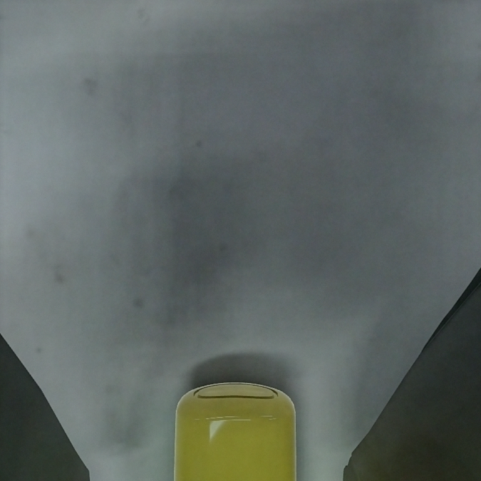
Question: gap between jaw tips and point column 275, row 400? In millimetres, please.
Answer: 13

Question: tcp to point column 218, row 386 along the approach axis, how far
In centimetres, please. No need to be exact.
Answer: 1

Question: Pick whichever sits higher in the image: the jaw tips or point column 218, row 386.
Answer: point column 218, row 386

